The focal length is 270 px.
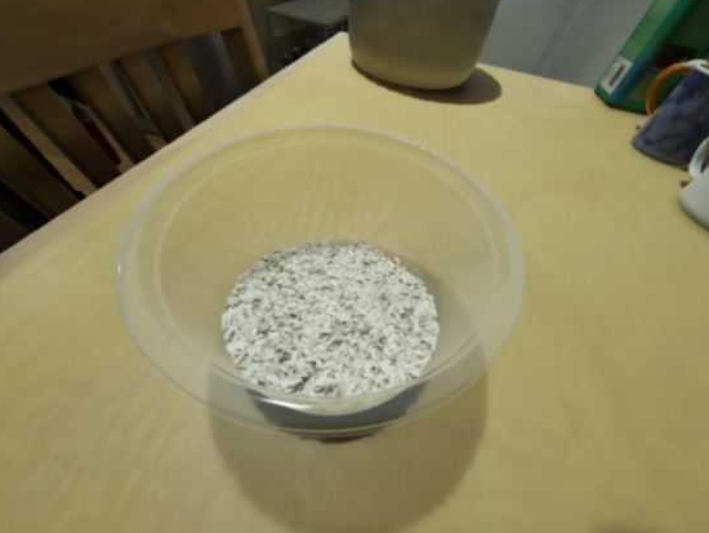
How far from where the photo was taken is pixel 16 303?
157 millimetres

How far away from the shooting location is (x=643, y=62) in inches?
13.76

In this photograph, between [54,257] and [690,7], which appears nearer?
[54,257]

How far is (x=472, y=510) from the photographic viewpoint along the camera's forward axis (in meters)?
0.111

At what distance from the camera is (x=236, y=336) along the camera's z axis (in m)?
0.126

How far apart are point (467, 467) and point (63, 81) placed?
58.7cm

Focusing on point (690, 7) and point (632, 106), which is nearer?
point (690, 7)

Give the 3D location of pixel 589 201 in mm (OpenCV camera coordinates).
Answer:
(240, -66, 242)

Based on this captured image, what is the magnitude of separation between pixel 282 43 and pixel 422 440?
1840 mm

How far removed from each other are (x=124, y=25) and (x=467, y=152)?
1.141ft

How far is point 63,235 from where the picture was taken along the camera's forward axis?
18.4cm

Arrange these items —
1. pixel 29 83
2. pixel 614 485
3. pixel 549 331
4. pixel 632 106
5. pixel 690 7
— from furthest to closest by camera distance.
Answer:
pixel 632 106, pixel 690 7, pixel 29 83, pixel 549 331, pixel 614 485

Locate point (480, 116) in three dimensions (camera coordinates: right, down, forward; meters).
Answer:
(0.179, -0.208, 0.341)

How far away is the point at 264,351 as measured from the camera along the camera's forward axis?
0.122 meters

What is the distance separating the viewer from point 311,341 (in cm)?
13.0

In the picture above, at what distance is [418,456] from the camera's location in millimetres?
121

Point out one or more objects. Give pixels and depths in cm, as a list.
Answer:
- wooden chair (93, 21): 23.3 cm
- clear bowl (215, 196): 12.4 cm

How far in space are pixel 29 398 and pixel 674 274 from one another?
40.8 centimetres
